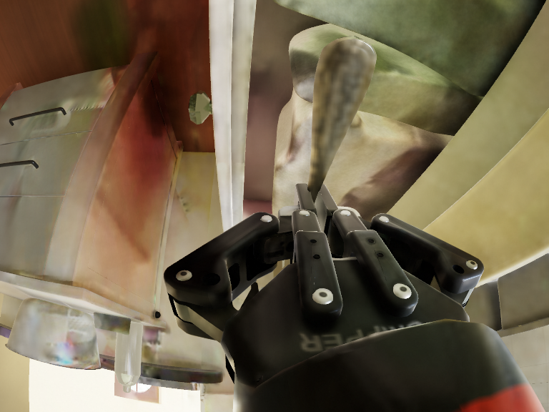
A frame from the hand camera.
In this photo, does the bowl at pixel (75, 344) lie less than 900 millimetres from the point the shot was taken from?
Yep.
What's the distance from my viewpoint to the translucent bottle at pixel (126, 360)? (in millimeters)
686
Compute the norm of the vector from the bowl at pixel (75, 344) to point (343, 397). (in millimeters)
852
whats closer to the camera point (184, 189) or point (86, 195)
point (86, 195)
